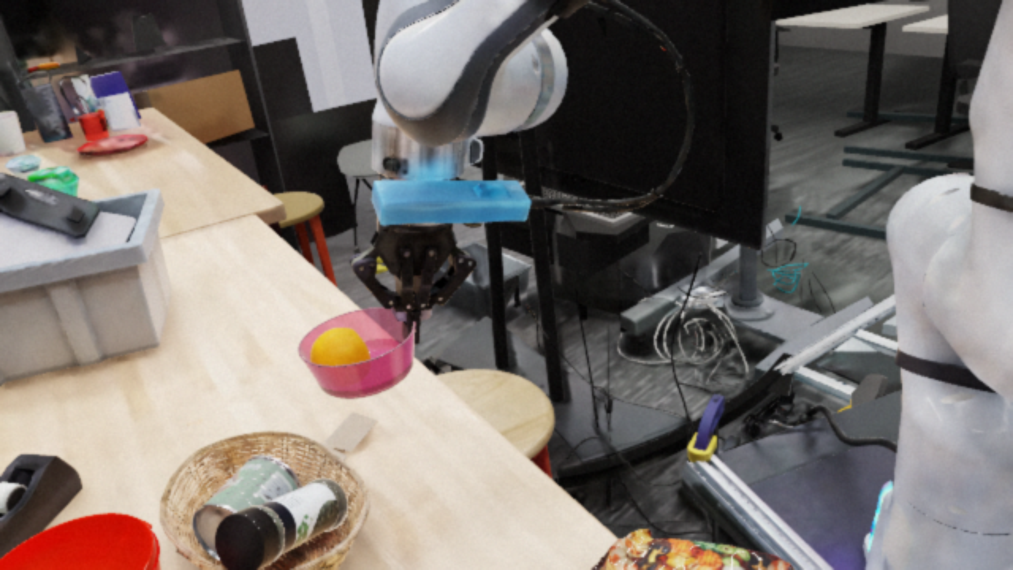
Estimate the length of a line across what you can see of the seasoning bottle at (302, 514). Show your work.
Actual size: about 4.4 cm
Edges: (293, 491), (312, 537)
Size in the image = sqrt((312 - 293)^2 + (537 - 491)^2) = 50 px
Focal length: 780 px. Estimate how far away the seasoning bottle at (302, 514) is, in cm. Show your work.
Distance from the camera = focal length * actual size / size in the image = 780 * 4.4 / 50 = 68.6 cm
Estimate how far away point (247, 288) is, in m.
1.292
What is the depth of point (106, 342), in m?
1.096
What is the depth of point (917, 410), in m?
0.614
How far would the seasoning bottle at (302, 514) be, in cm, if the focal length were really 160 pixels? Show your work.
Distance from the camera = focal length * actual size / size in the image = 160 * 4.4 / 50 = 14.1 cm
